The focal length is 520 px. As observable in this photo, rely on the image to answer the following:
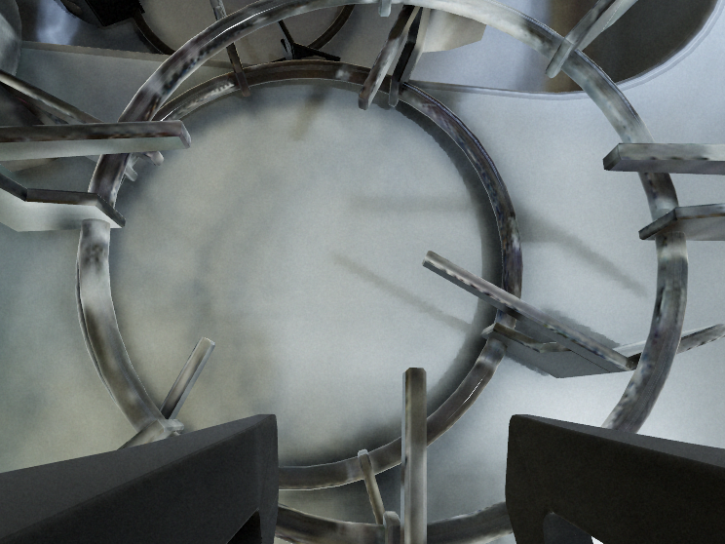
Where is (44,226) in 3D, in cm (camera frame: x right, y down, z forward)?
(-8.1, -1.1, 12.9)

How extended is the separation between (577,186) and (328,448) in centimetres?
12.9

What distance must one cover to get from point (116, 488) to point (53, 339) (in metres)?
0.17

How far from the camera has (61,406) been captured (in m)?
0.17

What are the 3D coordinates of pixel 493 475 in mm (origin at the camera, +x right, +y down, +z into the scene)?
(42, 65, 166)

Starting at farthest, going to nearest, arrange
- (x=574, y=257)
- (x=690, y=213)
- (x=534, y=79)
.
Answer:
1. (x=534, y=79)
2. (x=574, y=257)
3. (x=690, y=213)

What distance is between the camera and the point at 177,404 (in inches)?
4.86

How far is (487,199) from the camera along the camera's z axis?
190 mm

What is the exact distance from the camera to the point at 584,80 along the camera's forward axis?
0.14 m

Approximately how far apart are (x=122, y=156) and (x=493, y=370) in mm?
124

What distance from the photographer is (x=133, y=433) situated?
0.551 ft

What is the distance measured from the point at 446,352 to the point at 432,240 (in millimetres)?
40

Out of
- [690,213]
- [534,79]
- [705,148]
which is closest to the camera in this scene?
[705,148]

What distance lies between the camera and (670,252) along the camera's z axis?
129 millimetres

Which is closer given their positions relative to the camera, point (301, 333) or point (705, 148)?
point (705, 148)

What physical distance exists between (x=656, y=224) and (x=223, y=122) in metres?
0.15

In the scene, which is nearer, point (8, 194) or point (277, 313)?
point (8, 194)

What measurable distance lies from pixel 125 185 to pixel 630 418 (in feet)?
0.58

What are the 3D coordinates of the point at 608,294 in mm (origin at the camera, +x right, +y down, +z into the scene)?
(86, 8, 182)

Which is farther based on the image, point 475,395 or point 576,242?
point 576,242

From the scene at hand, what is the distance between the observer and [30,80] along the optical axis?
0.20m

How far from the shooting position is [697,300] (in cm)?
18.2

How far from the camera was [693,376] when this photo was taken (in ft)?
0.57
